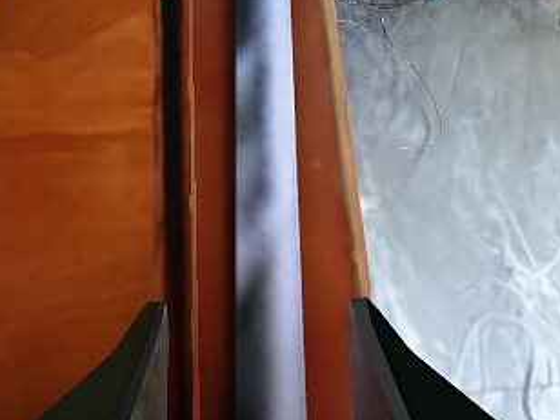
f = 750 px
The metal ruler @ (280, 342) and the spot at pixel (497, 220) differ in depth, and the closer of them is the metal ruler @ (280, 342).
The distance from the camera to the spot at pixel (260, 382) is 21.8 centimeters.
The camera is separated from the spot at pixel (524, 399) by 64.7 centimeters.
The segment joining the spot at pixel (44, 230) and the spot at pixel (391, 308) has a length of 46.7 centimeters.
